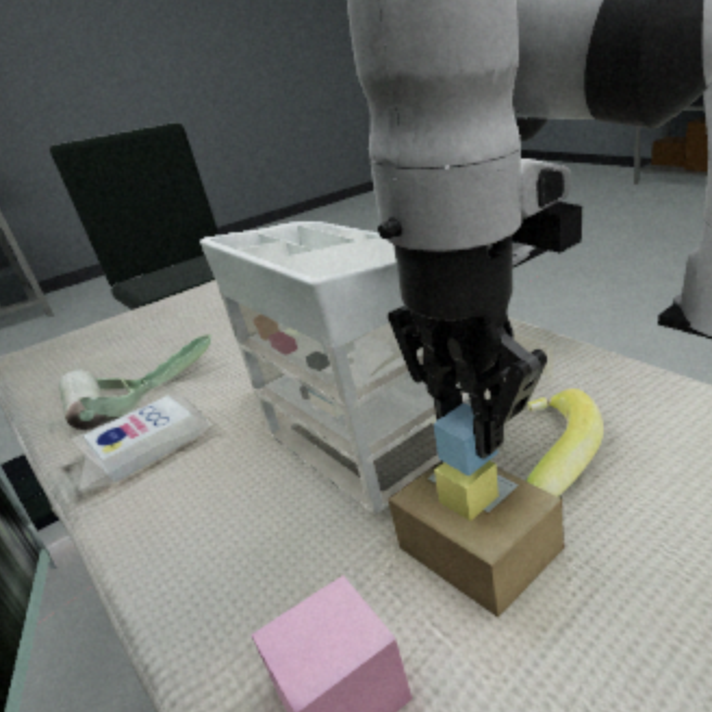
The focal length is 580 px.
Operator: So how far is the yellow banana near 578,417 from the lint roller near 85,404 in inches?
Robot: 24.0 in
Operator: What's the extra depth of the blue block near 456,437 beyond the pink cube near 344,697 in inches?
Robot: 2.2 in
Operator: From the camera, how far is the lint roller near 85,404 in inches?
Robot: 31.9 in
